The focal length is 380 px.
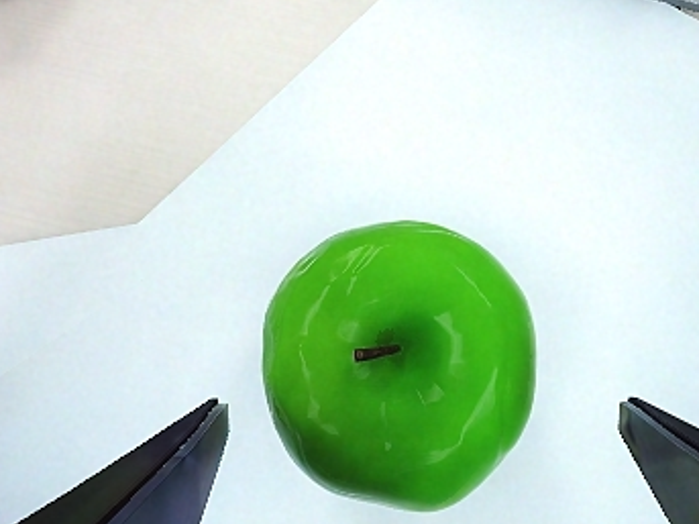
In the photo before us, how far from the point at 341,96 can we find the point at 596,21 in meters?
0.142

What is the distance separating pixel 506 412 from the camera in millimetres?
87

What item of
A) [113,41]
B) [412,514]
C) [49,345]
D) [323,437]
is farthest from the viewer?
[113,41]

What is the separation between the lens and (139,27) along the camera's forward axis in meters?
0.207

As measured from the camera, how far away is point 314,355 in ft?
0.313

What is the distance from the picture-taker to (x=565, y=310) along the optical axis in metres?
0.157

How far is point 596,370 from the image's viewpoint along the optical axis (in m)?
0.151

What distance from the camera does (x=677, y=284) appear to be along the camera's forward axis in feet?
0.508

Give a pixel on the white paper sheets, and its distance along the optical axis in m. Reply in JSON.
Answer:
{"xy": [11, 292], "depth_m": 0.179}

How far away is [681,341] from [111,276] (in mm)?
242

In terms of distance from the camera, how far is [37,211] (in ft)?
0.617

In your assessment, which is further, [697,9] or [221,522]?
[697,9]

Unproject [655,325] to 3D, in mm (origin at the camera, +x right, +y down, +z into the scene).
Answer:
(128, 26, 152)

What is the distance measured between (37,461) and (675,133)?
30.7cm

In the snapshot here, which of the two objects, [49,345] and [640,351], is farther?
[49,345]

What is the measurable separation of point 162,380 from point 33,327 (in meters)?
0.061

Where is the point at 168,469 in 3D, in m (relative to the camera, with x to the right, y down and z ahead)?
(-0.028, 0.033, 0.067)

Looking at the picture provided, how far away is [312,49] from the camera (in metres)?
0.196

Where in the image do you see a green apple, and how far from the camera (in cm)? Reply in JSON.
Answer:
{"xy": [447, 386], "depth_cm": 8.9}
